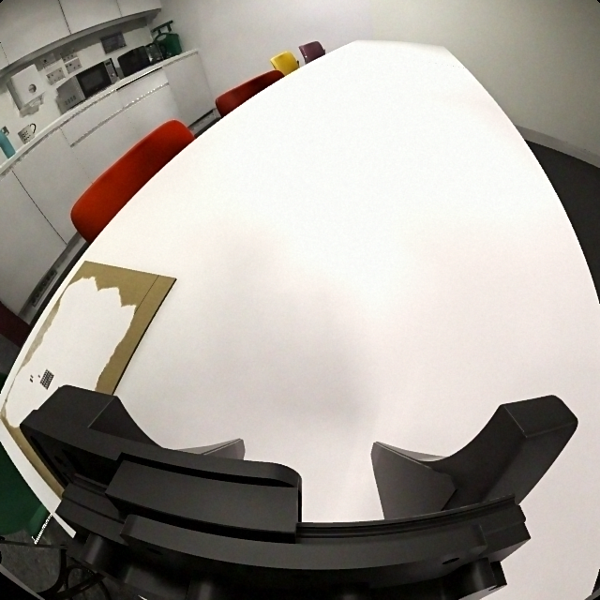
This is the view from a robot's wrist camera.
Which has the larger depth value, the spot at (152, 149) or the spot at (61, 320)? -> spot at (152, 149)
Is the spot at (228, 454) in excess of 7 centimeters from the lens? Write 1 for yes and 0 for no. -> 1
I'd like the distance from the camera to the spot at (141, 332). In cm, please. Digits only. -> 27.9
Which is at less depth: the spot at (28, 378) or the spot at (399, 462)? -> spot at (399, 462)
what is distance between the spot at (61, 320) and the spot at (228, 454)
In cm, please. Digits only. -> 36.1
What's the z-distance of the spot at (39, 329) from the camera, in cm? Digits only. -> 31.0
Could you tell me how far apart the spot at (141, 332) and the spot at (152, 149) really are, in cm? Digits only. -> 63.2
